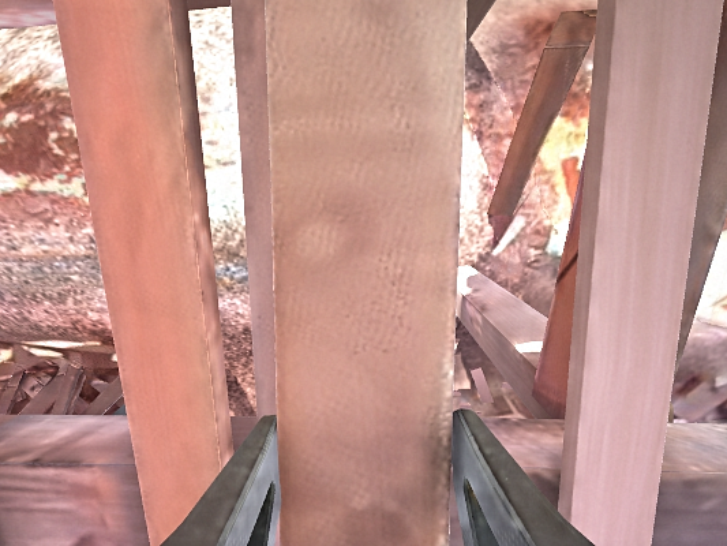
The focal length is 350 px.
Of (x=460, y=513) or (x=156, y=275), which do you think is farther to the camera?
(x=156, y=275)

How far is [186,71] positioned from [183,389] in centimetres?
12.2

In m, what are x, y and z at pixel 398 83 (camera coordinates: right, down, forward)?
(0.007, -0.038, 0.072)

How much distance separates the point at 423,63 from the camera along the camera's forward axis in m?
0.07

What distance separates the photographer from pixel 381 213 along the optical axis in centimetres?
7.7

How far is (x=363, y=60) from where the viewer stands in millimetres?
71

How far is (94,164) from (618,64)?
18.6 centimetres

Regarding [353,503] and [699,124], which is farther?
[699,124]

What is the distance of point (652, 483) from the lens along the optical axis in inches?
6.23

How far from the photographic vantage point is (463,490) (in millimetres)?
85

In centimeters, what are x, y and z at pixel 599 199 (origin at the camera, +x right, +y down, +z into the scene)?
(8.6, -2.7, 13.2)

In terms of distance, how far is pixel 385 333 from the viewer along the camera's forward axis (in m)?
0.08

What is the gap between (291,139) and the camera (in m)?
0.07

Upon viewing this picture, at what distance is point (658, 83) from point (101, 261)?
209 mm

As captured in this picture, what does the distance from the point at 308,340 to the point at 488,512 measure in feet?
0.16

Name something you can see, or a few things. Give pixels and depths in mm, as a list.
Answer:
- wooden slat (137, 180): 126 mm

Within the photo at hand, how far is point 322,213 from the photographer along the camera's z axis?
76 millimetres

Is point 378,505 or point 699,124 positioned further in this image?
point 699,124
